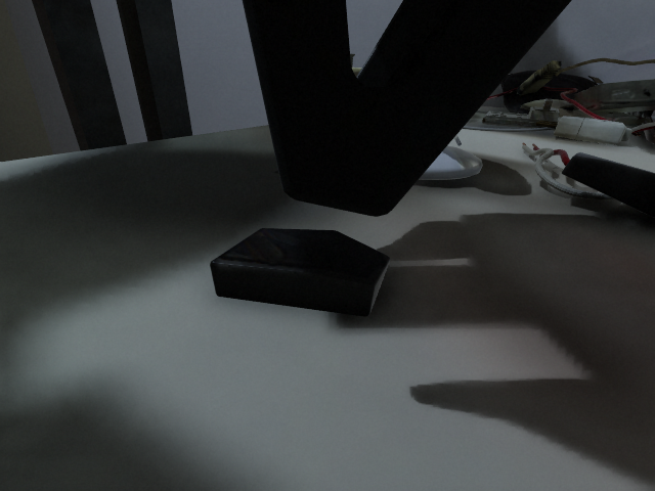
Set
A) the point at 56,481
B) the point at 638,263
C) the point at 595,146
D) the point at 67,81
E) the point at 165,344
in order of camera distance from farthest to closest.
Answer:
the point at 67,81, the point at 595,146, the point at 638,263, the point at 165,344, the point at 56,481

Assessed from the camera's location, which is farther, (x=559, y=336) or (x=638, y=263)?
(x=638, y=263)

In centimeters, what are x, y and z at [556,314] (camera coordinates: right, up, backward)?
(5.7, -1.7, -8.1)

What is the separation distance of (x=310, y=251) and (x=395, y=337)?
0.029m

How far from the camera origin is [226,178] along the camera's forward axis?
6.70 inches

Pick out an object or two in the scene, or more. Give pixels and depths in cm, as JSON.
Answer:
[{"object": "small black block", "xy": [237, 274], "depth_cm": 7.8}, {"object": "white wire", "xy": [573, 193], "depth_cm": 15.7}, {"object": "white plug", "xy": [615, 132], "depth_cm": 28.4}]

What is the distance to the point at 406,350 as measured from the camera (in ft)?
0.226

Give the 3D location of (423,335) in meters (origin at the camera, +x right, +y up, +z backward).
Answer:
(0.021, -0.020, -0.073)

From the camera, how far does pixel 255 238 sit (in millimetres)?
88

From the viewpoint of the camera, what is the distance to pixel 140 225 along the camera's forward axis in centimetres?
11.8

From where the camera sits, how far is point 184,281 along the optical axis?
0.088 m

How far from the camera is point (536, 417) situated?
0.056 metres

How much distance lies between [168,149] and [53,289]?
0.538 feet

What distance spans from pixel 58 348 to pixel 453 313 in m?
0.087

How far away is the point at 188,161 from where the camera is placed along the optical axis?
0.651ft

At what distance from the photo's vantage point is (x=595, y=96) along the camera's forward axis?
355mm

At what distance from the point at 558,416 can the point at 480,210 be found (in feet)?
0.327

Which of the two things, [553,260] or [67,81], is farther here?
[67,81]
